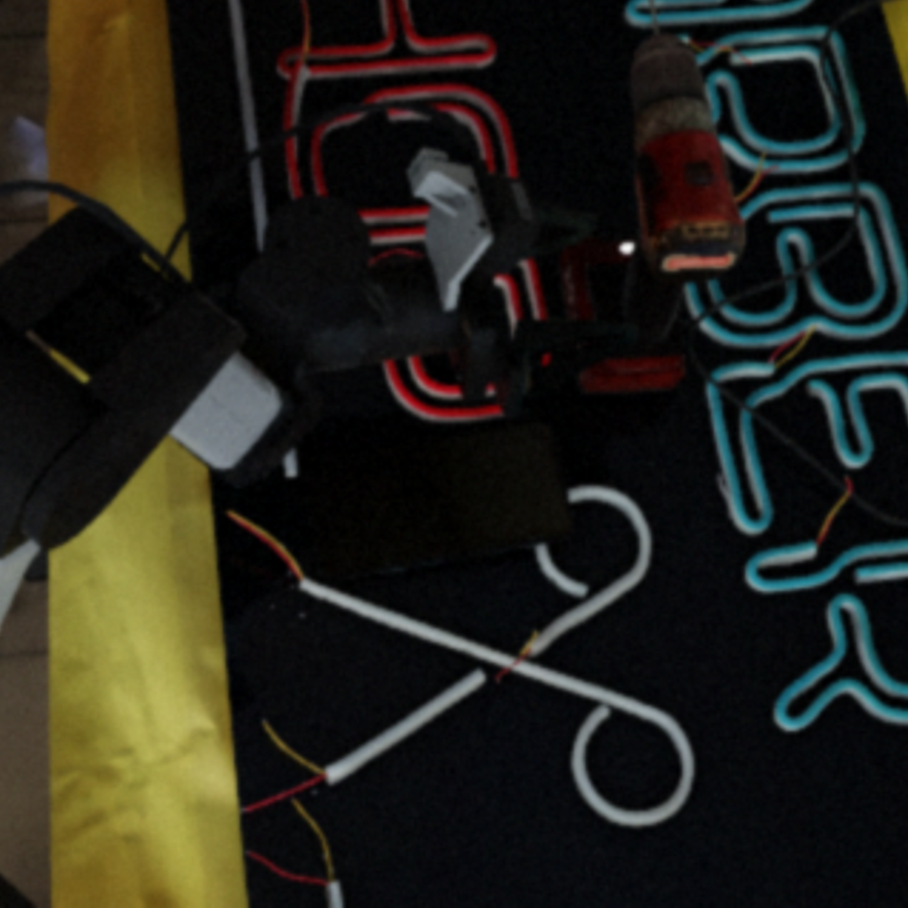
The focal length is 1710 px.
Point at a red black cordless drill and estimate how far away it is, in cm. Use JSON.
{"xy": [689, 212], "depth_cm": 90.6}
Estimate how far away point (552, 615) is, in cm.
104.2
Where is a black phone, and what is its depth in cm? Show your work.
Location: (395, 523)
Edge pixels: (308, 522), (565, 477)
Size in pixels = sqrt((565 - 308)**2 + (522 - 477)**2) = 261 px
True size ~ 16.2 cm
Depth = focal length * true size / size in pixels = 1710 * 16.2 / 261 = 106.1 cm
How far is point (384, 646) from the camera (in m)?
1.028
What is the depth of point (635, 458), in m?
1.086
